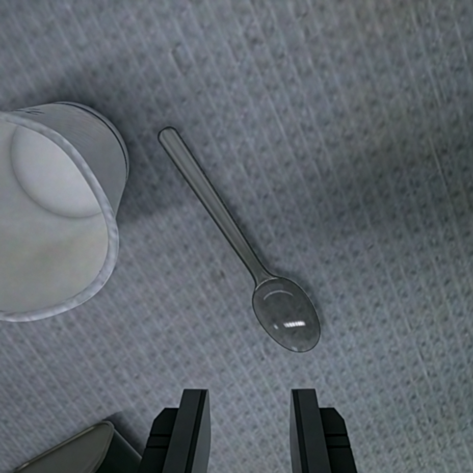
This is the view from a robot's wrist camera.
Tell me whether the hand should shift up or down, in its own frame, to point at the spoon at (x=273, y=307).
down
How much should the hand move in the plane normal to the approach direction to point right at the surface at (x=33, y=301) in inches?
left 3.2 inches; up 0.4 inches
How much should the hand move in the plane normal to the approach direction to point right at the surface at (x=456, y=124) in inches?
right 3.7 inches; up 2.5 inches
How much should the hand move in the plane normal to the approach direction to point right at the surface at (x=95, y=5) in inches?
left 2.6 inches; up 4.4 inches
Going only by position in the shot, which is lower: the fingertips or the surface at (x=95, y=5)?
the fingertips
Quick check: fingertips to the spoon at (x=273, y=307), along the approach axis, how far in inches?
5.0 inches
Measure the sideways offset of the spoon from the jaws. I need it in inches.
right 0.4 inches
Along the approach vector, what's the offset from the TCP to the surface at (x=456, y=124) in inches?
5.1 inches
